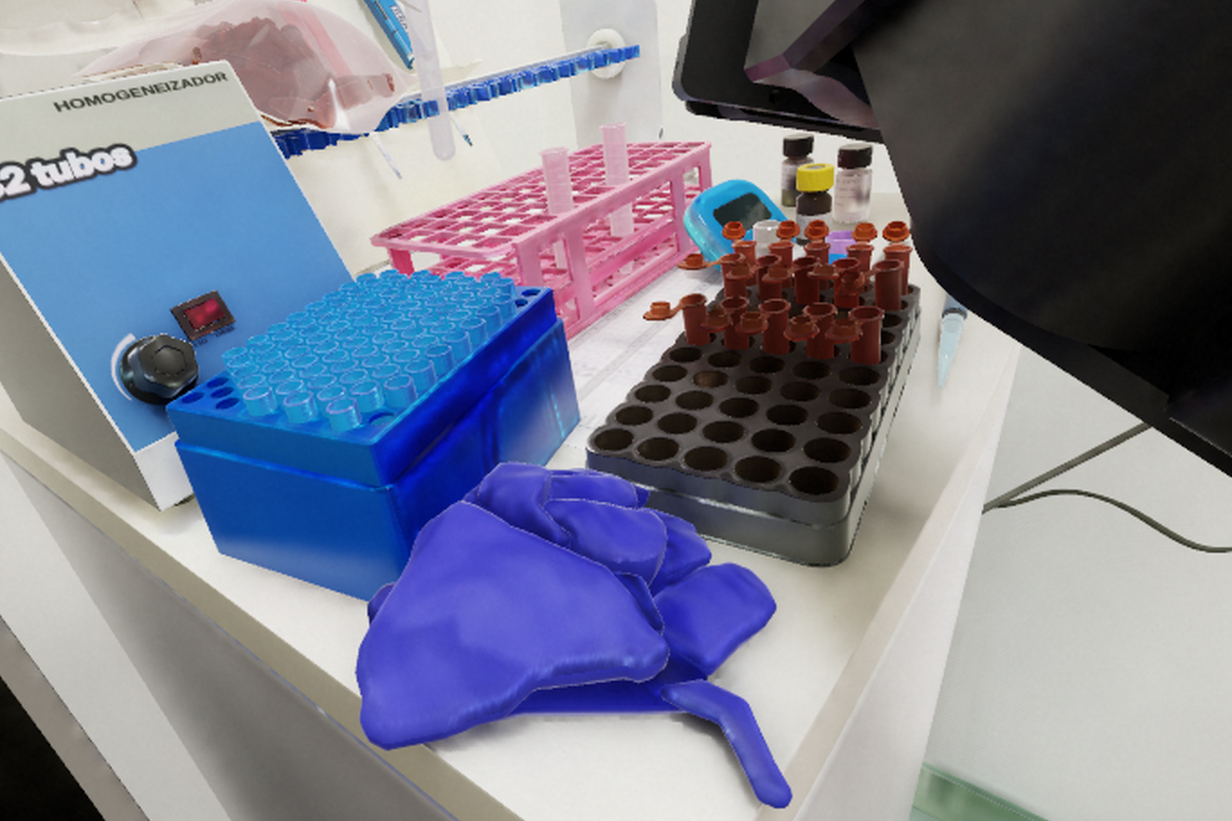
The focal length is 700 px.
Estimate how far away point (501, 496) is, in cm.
21.4
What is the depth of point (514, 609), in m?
0.19
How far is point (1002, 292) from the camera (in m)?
0.11
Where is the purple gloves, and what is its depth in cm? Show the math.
Location: (507, 593)
Edges: (376, 593), (740, 647)
Size in pixels = √((740 − 376)² + (647 − 593)²) = 368 px
True size ≈ 10.7 cm
Distance from the camera = focal length × true size / size in pixels = 700 × 10.7 / 368 = 20.4 cm
